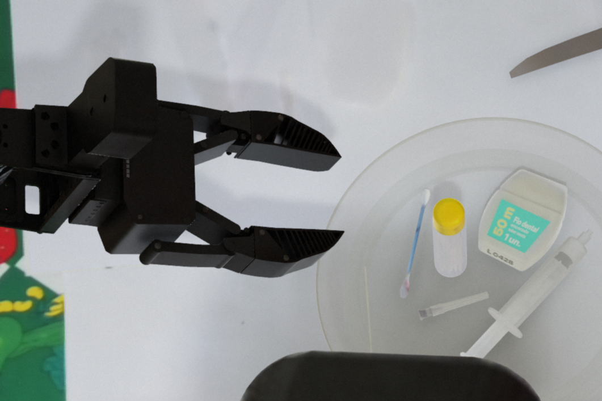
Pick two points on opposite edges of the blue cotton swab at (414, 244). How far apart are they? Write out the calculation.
Physical span: about 8.0 cm
Opposite edges: (402, 297), (427, 188)
Span in pixels = sqrt((427 - 402)^2 + (297 - 188)^2) = 112 px
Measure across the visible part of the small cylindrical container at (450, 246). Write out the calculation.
Physical span: about 2.2 cm
Opposite edges: (433, 247), (466, 246)
Span in pixels = sqrt((466 - 433)^2 + (247 - 246)^2) = 33 px
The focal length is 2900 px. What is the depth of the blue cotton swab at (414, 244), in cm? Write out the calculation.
Distance = focal length * physical span / span in pixels = 2900 * 8.0 / 112 = 207.1 cm
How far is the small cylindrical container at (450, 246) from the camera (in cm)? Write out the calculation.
Distance = focal length * physical span / span in pixels = 2900 * 2.2 / 33 = 193.3 cm
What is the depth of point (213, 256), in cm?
178.3
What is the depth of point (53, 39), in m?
2.039
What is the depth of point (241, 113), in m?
1.821
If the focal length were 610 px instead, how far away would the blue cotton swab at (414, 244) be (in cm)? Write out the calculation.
Distance = focal length * physical span / span in pixels = 610 * 8.0 / 112 = 43.6 cm
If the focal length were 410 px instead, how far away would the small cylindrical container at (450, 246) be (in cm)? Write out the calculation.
Distance = focal length * physical span / span in pixels = 410 * 2.2 / 33 = 27.3 cm
